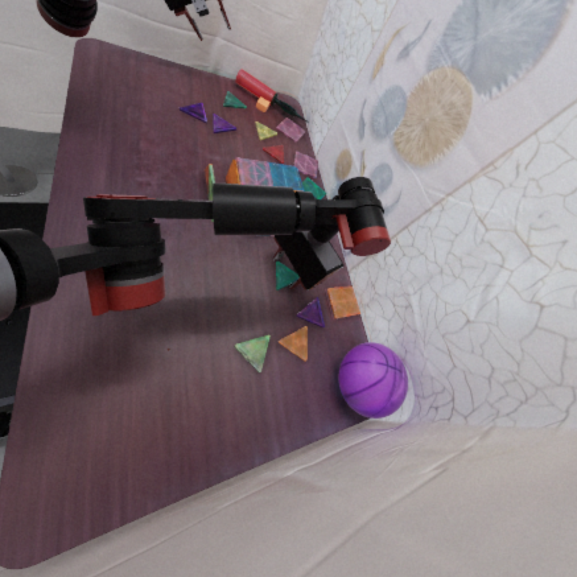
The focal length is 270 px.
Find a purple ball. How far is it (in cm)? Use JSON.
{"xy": [370, 384], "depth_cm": 47.3}
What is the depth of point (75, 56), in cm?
63.4
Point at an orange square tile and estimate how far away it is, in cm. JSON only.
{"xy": [345, 301], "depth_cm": 66.3}
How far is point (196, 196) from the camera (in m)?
0.61
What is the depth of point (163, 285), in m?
0.30
